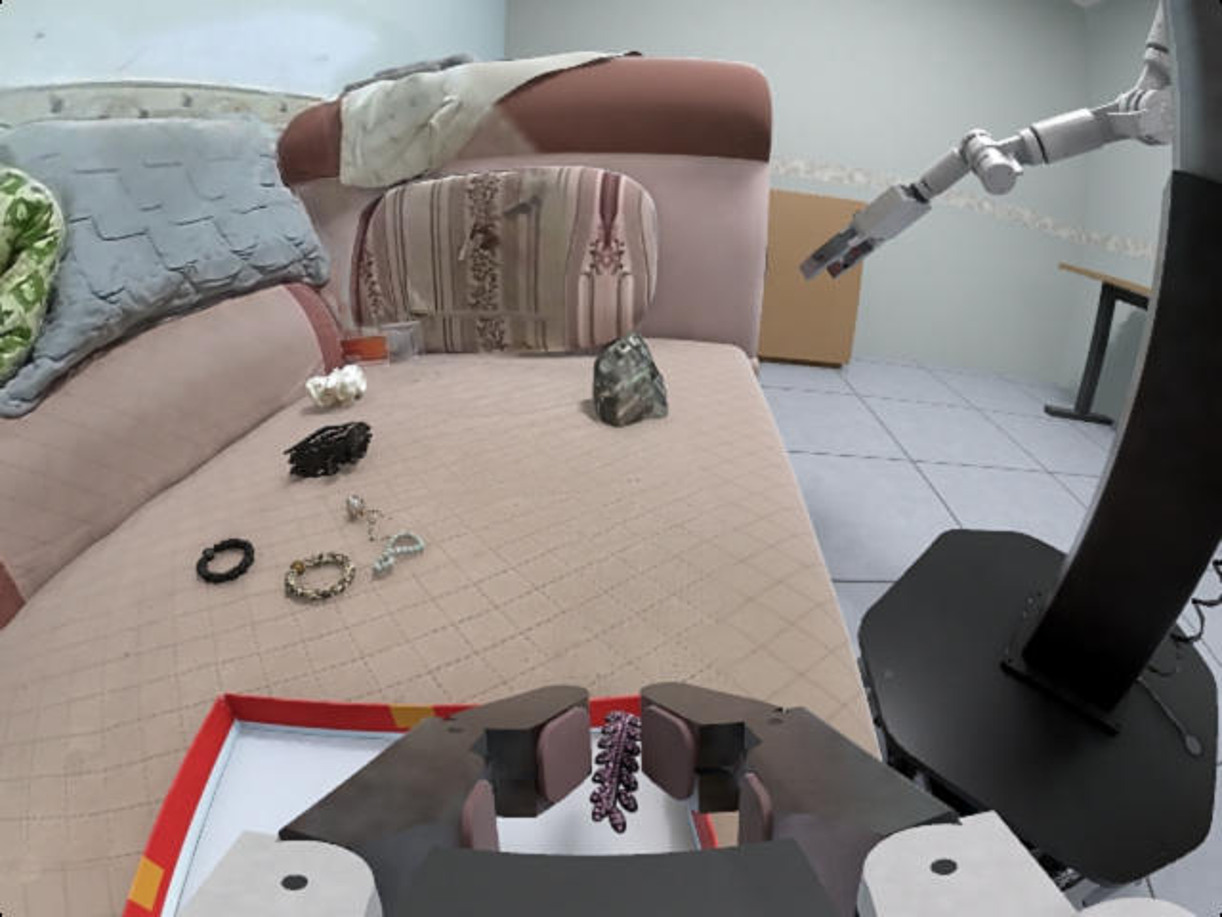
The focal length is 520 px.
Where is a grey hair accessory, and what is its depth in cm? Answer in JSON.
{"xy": [623, 365], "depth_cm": 67.8}
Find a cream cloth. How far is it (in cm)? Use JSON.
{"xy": [407, 149], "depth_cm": 90.7}
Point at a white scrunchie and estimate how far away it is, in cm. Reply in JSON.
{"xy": [356, 386], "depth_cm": 68.8}
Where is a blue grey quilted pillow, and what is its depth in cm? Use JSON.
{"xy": [170, 211], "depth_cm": 47.8}
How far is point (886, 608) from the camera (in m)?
0.538
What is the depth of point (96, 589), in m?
0.308
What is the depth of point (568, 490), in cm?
51.8
